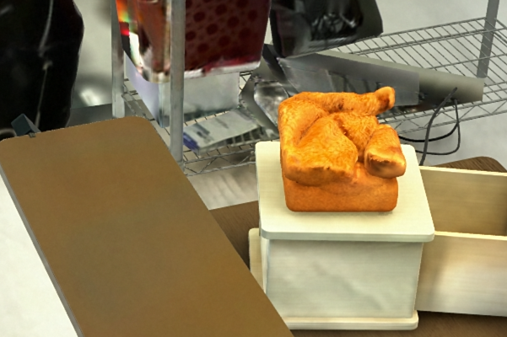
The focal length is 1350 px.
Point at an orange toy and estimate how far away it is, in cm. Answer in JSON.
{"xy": [344, 165], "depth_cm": 115.4}
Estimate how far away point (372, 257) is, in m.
1.188
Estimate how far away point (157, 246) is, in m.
1.110
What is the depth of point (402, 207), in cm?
119.7
